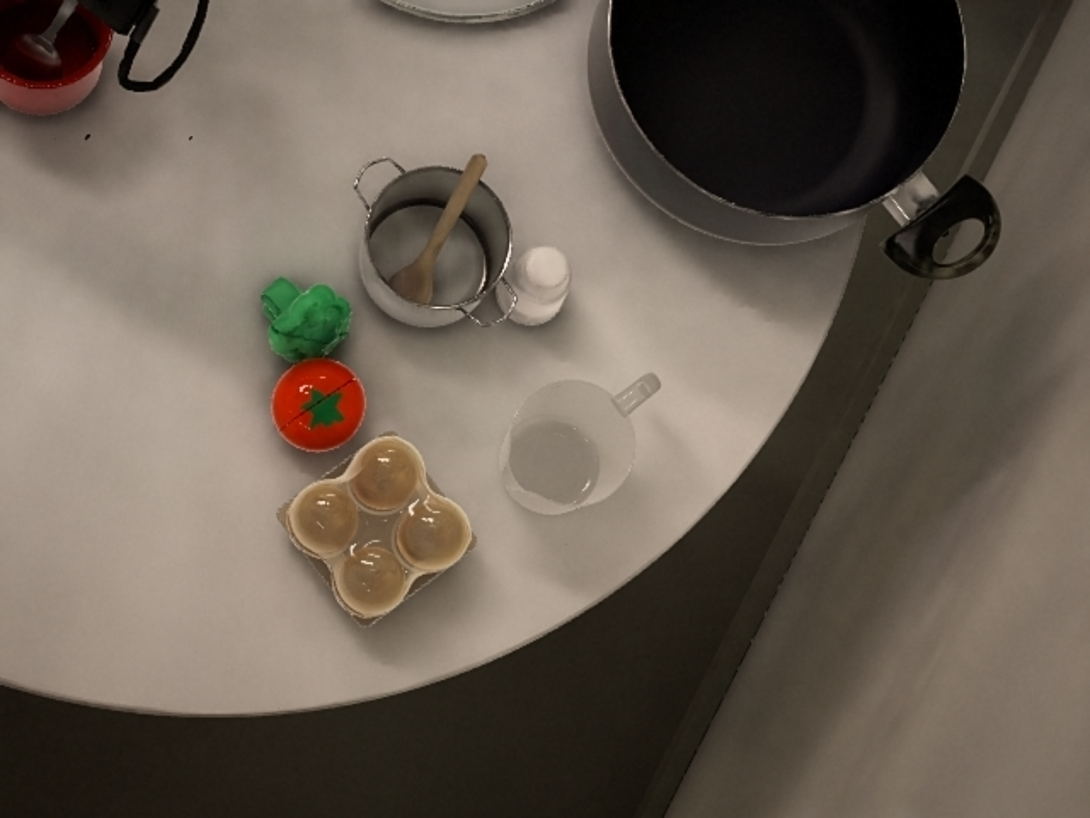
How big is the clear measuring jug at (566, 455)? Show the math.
True size ≈ 9.3 cm
Edge pixels: (546, 514), (592, 383)
Size in the image = √((592 - 546)² + (514 - 383)²) = 139 px
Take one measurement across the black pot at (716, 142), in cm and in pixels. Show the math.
True size ≈ 22.6 cm
Edge pixels: (605, 139), (943, 139)
Size in the image = 943 - 605 = 338 px
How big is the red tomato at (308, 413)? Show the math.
True size ≈ 6.1 cm
Edge pixels: (284, 438), (351, 371)
Size in the image = √((351 - 284)² + (438 - 371)²) = 95 px
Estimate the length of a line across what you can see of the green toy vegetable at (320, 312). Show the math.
True size ≈ 5.2 cm
Edge pixels: (272, 323), (349, 306)
Size in the image = √((349 - 272)² + (323 - 306)²) = 79 px
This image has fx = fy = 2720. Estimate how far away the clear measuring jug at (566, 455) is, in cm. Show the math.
Depth = focal length · true size / size in the image = 2720 · 9.3 / 139 = 182.0 cm
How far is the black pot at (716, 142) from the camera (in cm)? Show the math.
Depth = focal length · true size / size in the image = 2720 · 22.6 / 338 = 181.9 cm
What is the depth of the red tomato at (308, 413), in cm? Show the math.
Depth = focal length · true size / size in the image = 2720 · 6.1 / 95 = 174.7 cm
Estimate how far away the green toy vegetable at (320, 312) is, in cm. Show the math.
Depth = focal length · true size / size in the image = 2720 · 5.2 / 79 = 179.0 cm
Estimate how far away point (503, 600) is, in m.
1.78
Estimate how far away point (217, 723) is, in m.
2.48
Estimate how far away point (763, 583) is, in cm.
256.6
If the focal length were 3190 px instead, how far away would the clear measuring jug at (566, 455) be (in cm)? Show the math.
Depth = focal length · true size / size in the image = 3190 · 9.3 / 139 = 213.4 cm
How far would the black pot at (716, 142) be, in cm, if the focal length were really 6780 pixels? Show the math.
Depth = focal length · true size / size in the image = 6780 · 22.6 / 338 = 453.3 cm
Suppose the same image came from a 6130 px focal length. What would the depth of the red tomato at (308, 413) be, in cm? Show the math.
Depth = focal length · true size / size in the image = 6130 · 6.1 / 95 = 393.6 cm
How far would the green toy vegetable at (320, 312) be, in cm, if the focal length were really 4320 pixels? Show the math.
Depth = focal length · true size / size in the image = 4320 · 5.2 / 79 = 284.4 cm
